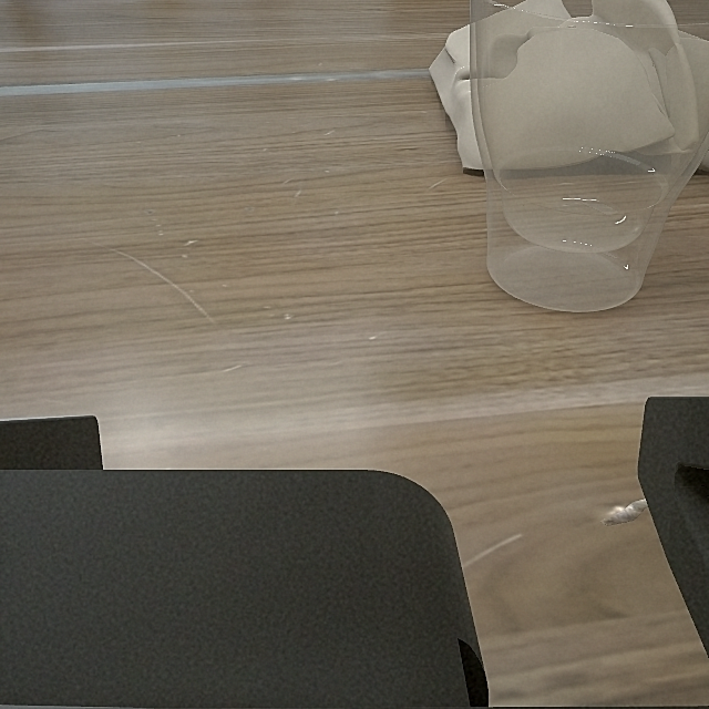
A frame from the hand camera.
### Please tell me the depth of the spot at x=22, y=26 as seen from the camera. Use m. No need to be exact. Number only.
0.64

### I want to know how far the spot at x=503, y=698 is from the camera. Use m. No need to be exact. Number only.
0.18

### What's the depth to the spot at x=116, y=538? Use m. No need to be exact. Number only.
0.05

### Estimate the camera's range to the spot at x=61, y=583. Use m. No need to be exact. Number only.
0.04

### 0.13 m: is the spot at x=411, y=400 farther than that from the camera? Return a boolean.
True

### At what distance from the camera does the spot at x=0, y=158 appear? Use m. No need to be exact. Number only.
0.42

